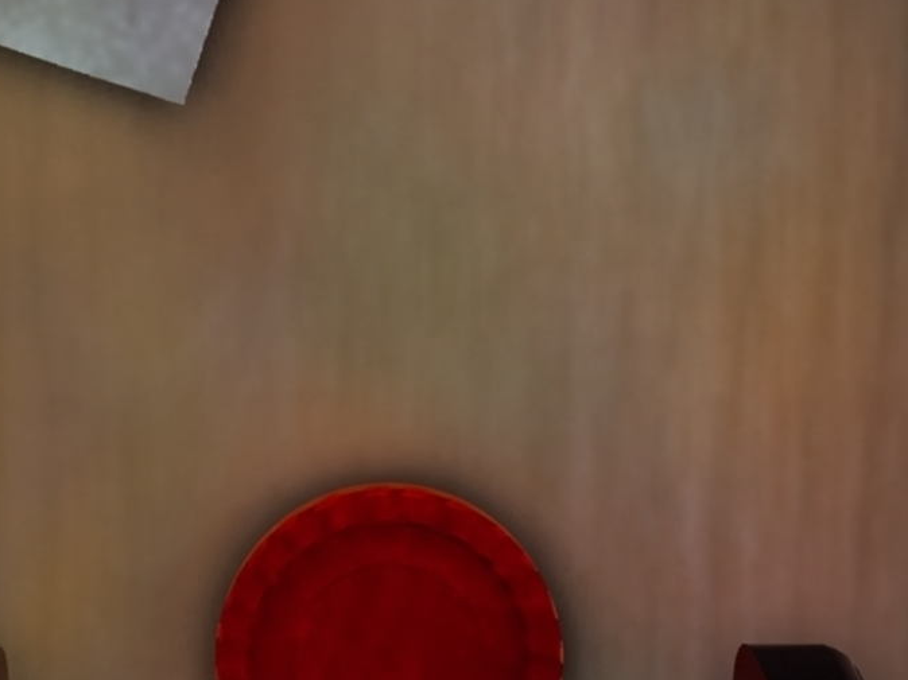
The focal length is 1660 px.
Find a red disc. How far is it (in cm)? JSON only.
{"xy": [412, 657], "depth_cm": 15.4}
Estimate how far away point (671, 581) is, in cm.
15.7
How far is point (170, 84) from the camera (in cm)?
15.0
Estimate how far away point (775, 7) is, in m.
0.153
